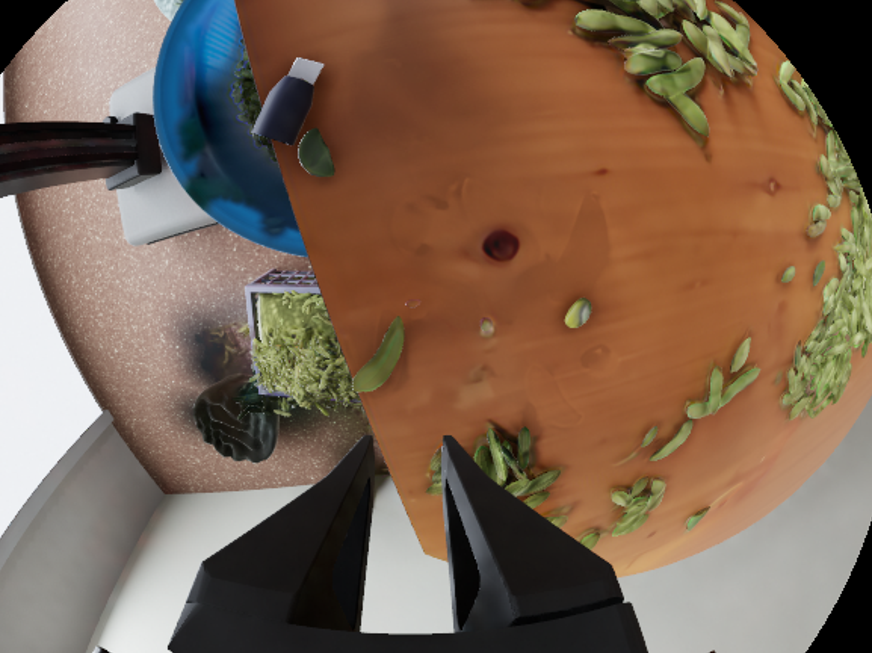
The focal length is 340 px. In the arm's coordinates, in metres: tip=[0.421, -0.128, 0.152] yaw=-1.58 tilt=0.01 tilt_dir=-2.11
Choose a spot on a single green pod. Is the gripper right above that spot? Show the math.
Single green pod: pixel (371, 381)
Where the gripper would land: (407, 368)
Offset right in the picture ≈ -0.018 m
Offset up in the picture ≈ -0.005 m
Picture right, in the arm's axes = (cos(yaw), sin(yaw)) = (cos(-1.58), sin(-1.58)) = (-0.009, -1.000)
Picture up, in the arm's axes = (-sin(yaw), cos(yaw)) = (1.000, -0.009)
Move = offset right · picture right + offset up · picture up = -0.018 · (-0.009, -1.000) + (-0.005) · (1.000, -0.009) = (-0.005, 0.018) m
Goal = tip + move = (0.421, -0.128) + (-0.005, 0.018) = (0.416, -0.110) m
Distance to move = √((-0.005)² + 0.018²) = 0.019 m
Lined up (within 0.02 m)? 0.019 < 0.02, so yes
